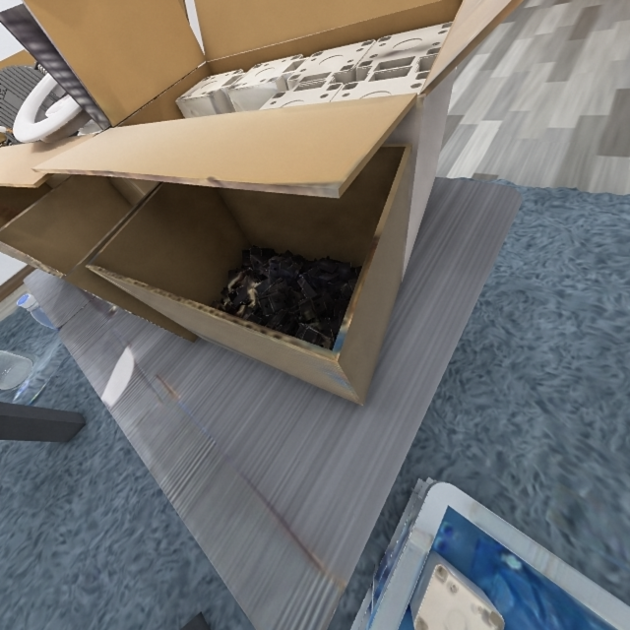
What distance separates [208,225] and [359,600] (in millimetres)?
450

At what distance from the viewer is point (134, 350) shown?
0.250 meters

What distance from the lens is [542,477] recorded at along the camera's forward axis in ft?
0.967

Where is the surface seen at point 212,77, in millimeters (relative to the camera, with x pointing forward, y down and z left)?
(272, -277, 120)

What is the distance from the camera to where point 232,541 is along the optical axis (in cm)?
14.7

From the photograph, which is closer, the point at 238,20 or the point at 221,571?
the point at 221,571

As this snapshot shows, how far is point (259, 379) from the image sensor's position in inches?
7.81

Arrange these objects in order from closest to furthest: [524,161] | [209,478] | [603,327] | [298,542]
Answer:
[298,542] < [209,478] < [603,327] < [524,161]

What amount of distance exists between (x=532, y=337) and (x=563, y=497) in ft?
0.705

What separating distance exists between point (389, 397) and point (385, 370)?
0.019 meters

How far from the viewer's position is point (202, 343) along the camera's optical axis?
0.764ft

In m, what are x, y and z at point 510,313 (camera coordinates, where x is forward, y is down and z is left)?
(0.404, -0.003, -0.339)

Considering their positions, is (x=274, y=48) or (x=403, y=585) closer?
(x=403, y=585)

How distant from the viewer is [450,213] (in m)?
0.241

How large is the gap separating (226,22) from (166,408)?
1.301 ft

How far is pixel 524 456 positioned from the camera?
1.007 feet

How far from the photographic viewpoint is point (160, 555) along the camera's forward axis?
0.346 meters
